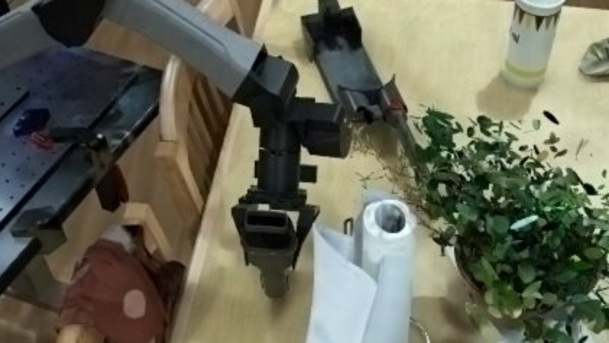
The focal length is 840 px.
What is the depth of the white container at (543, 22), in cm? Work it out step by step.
Real span ≈ 8.0 cm
Edges: (510, 28), (555, 35)
Apparent span = √((555 - 510)² + (35 - 28)²) = 46 px
Distance = focal length · real span / apparent span = 840 · 8.0 / 46 = 146.1 cm
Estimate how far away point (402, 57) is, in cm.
157.6
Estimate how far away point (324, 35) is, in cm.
158.1
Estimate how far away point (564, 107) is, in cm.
152.4
